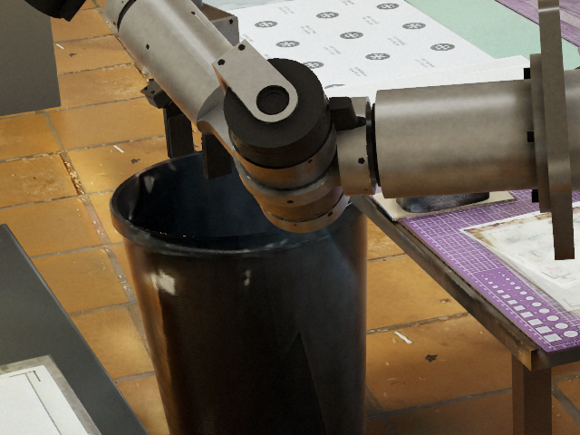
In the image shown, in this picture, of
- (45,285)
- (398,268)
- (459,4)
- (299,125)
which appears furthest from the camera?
(398,268)

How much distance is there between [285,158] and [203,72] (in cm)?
17.2

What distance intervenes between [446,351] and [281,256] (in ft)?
2.90

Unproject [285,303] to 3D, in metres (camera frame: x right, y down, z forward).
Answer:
(-0.007, 0.126, 2.616)

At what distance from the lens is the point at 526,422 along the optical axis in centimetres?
202.5

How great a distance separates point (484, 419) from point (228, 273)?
75.3 cm

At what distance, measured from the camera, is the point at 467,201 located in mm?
1951

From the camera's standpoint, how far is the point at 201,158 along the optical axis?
291.0cm

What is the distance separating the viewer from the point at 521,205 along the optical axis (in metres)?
1.95

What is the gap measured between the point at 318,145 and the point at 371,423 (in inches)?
75.23

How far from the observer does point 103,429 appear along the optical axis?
130.6cm

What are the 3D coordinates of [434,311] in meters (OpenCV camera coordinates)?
(0.287, 0.187, 3.548)

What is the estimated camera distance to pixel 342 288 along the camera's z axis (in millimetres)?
2669

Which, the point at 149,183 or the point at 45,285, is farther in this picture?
the point at 149,183

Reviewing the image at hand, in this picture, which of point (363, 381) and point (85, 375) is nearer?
point (85, 375)

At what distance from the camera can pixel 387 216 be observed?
6.412ft

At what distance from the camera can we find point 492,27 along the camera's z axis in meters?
2.57
